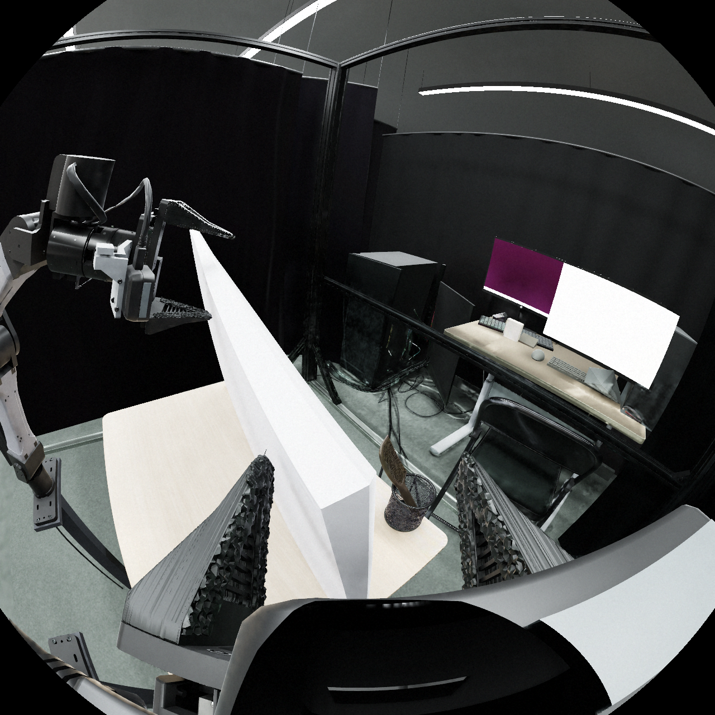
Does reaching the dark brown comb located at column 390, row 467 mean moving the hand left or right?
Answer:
From what I can see, right.
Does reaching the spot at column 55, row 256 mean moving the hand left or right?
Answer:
From what I can see, left.
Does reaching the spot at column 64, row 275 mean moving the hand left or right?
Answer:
From what I can see, left.
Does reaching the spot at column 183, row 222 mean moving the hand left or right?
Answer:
From what I can see, left.
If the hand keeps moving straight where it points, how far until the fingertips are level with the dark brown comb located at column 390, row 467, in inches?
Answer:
Approx. 8.7 inches.
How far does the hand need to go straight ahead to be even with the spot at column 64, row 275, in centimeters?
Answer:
About 16.1 centimeters along the axis.
